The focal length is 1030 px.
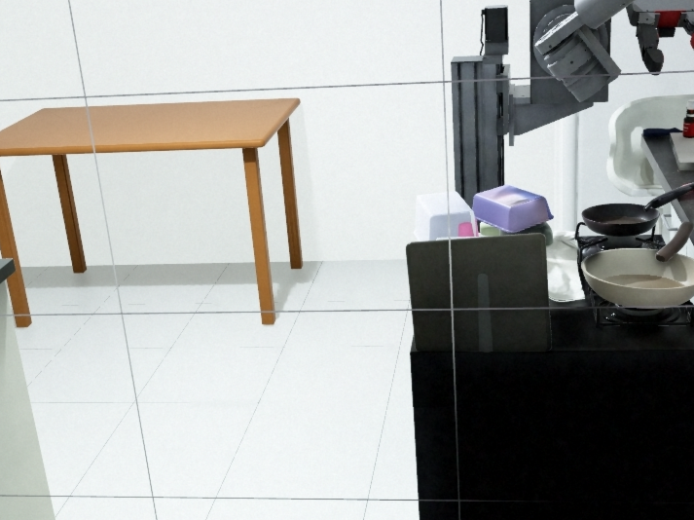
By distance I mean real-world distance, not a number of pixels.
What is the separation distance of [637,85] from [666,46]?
0.161 meters

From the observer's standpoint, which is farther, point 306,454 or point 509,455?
point 306,454

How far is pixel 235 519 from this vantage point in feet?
9.528

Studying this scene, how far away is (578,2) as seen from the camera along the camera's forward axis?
206.8cm

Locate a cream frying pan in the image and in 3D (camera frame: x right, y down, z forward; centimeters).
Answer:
(622, 283), at (46.1, 4.0, 171.8)

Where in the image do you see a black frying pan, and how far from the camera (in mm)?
(627, 215), 2031 mm

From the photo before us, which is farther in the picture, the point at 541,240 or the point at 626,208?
the point at 626,208

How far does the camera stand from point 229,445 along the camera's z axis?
3.299 meters

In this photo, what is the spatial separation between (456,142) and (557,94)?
31.2cm

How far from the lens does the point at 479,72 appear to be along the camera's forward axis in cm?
256.8

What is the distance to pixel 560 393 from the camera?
163.3 centimetres

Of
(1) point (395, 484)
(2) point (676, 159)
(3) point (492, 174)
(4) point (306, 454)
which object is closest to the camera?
(2) point (676, 159)

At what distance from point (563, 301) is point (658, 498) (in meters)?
0.364

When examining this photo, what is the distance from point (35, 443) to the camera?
94.11 inches

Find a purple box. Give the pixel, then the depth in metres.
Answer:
(495,209), 1.999 metres

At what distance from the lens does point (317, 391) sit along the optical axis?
3.605 meters

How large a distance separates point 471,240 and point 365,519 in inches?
58.99

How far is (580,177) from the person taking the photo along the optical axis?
379.7 centimetres

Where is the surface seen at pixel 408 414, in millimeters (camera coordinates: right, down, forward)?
(203, 511, 3404)

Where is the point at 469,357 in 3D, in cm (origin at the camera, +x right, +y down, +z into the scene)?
(19.5, 15.5, 163.2)
